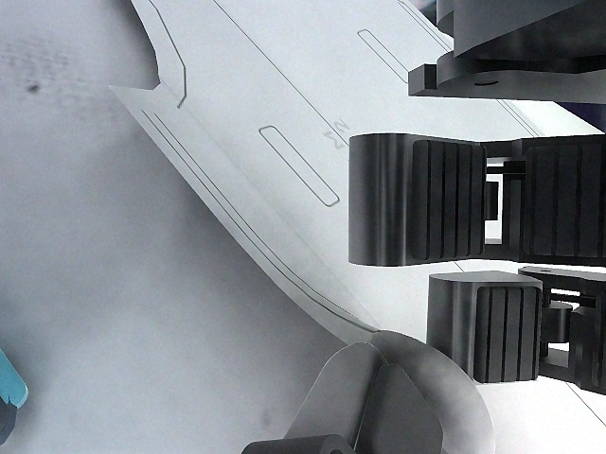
- From the camera, how far is point (226,289)? Answer in a sentence.
- Measured from the camera, point (226,289) is 15.8 cm away.
- Estimate depth: point (509,26). Answer in a sentence.
- Measured from the camera, point (509,26) is 4.3 cm away.
- How far is point (597,191) from me, looking through this camera? Answer in a sentence.
- Point (597,191) appears at a camera distance of 8.2 cm.
- Depth estimate for point (575,222), please. Answer in a sentence.
- Seen from the camera, point (575,222) lies at a depth of 8.5 cm.
- Looking at this photo, what's the depth of point (262,305)? Answer in a sentence.
- Measured from the camera, point (262,305) is 16.0 cm away.
